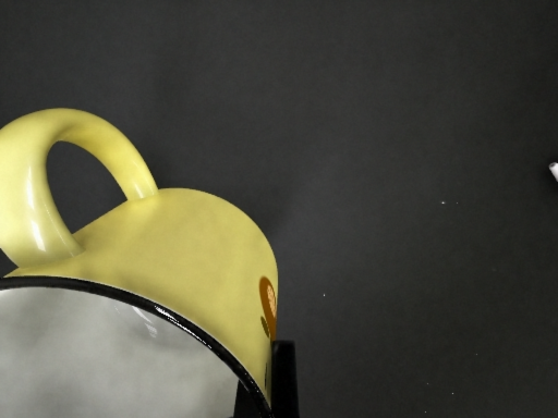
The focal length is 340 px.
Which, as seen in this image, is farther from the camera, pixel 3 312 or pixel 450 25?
pixel 450 25

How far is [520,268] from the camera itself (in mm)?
222

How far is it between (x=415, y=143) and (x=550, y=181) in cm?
8.7

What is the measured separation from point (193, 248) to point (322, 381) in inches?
8.06

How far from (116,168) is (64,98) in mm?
93

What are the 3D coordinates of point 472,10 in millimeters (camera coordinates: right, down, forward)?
(97, -100, 170)

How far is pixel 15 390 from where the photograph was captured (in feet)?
0.363

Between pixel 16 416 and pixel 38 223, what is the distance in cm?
7.8

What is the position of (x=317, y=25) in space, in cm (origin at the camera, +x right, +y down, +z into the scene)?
(2.0, -9.3, 17.1)

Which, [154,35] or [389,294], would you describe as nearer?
[154,35]

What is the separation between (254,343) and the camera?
90mm

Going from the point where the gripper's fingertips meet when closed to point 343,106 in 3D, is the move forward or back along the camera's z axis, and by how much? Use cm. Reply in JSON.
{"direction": "forward", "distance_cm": 7.8}

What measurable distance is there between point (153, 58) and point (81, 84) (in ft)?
0.138

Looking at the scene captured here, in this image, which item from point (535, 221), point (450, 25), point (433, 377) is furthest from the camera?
point (433, 377)

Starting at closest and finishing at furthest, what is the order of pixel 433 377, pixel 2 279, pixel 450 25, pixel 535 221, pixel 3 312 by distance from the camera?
pixel 2 279, pixel 3 312, pixel 450 25, pixel 535 221, pixel 433 377

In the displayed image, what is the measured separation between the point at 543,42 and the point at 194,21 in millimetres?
180

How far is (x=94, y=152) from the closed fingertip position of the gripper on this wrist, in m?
0.092

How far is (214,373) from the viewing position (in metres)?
0.149

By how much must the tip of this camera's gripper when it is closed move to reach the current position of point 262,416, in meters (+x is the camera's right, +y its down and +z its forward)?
(-0.001, -0.002, -0.031)

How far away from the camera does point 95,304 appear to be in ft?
0.496

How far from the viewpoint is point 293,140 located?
192 millimetres

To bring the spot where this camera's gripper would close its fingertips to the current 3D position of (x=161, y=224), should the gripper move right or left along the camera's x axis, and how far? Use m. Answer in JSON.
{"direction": "left", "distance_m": 0.033}

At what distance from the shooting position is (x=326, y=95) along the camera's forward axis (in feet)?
0.601

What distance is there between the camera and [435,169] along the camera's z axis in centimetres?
19.8

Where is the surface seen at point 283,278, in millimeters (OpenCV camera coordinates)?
(3, 46, 223)

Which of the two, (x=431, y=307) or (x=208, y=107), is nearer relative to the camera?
(x=208, y=107)

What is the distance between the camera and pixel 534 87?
7.20 inches
